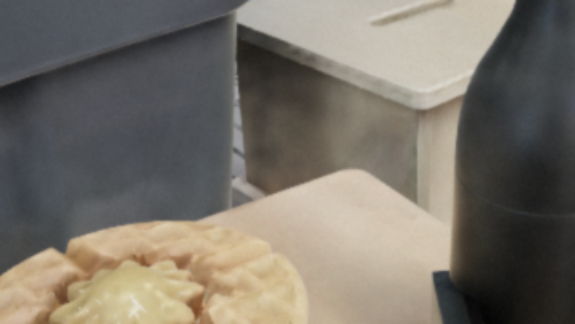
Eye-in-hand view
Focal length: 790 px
Is the camera more than 7.4 centimetres away from the black toy bottle @ (527, 247)? Yes.
what is distance of the spot at pixel (393, 245) to the camera
Write numbers in words. Twenty-two centimetres.
Determine the distance from the spot at pixel (157, 157) to the black toy bottle @ (527, 247). Write numbers in words. Nineteen centimetres.
Report the depth value at the spot at pixel (157, 157). Write numbers in words. Thirty centimetres.
Give me the depth of the spot at pixel (216, 110). Write numbers in words. Thirty-one centimetres.
